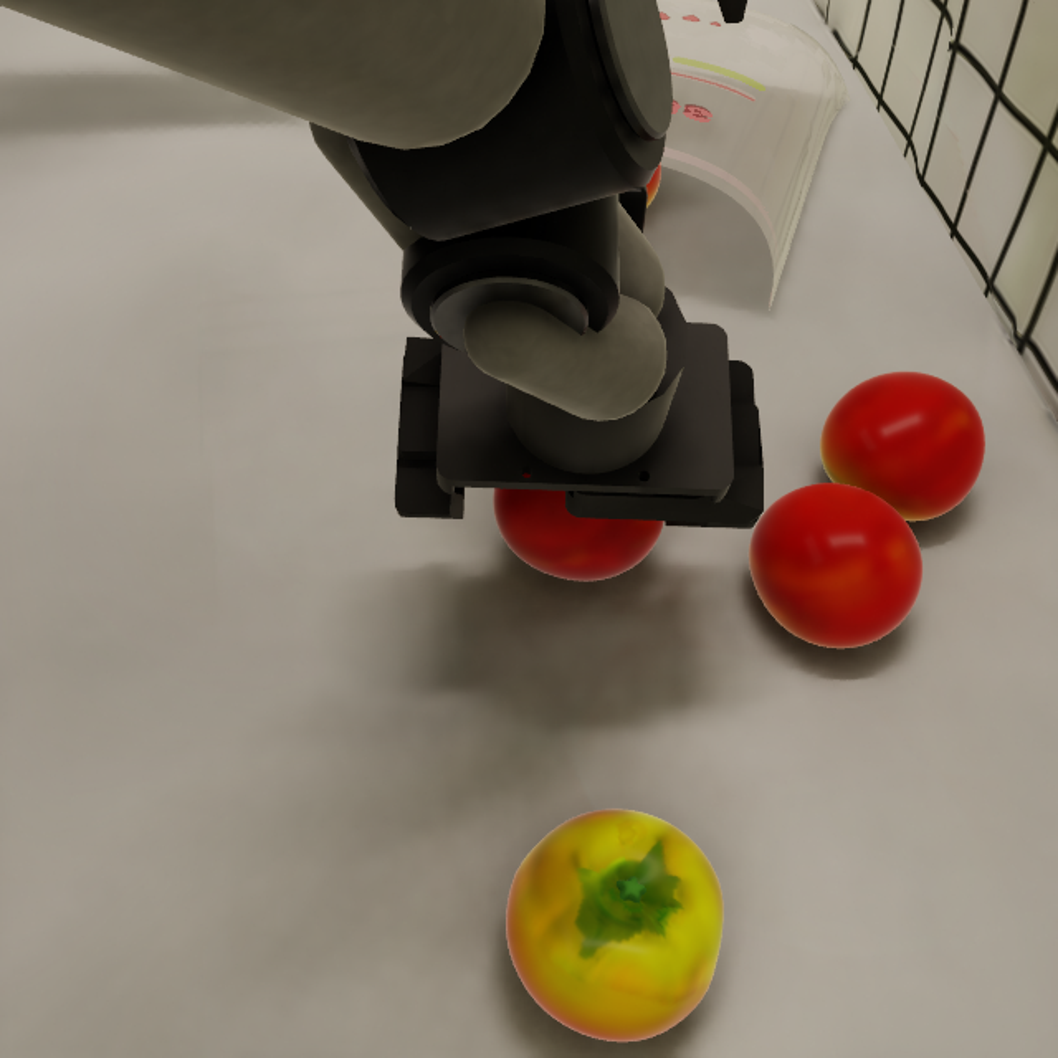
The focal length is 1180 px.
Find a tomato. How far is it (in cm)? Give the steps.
Position in the image: (655, 916)
Edges: (591, 1036), (636, 812)
Size in the image = √((636 − 591)² + (1036 − 812)²) = 228 px
True size ≈ 7.3 cm
Depth = focal length × true size ÷ size in the image = 1180 × 7.3 ÷ 228 = 37.8 cm
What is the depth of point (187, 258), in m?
0.675
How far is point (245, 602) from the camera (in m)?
0.519
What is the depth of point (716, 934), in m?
0.388
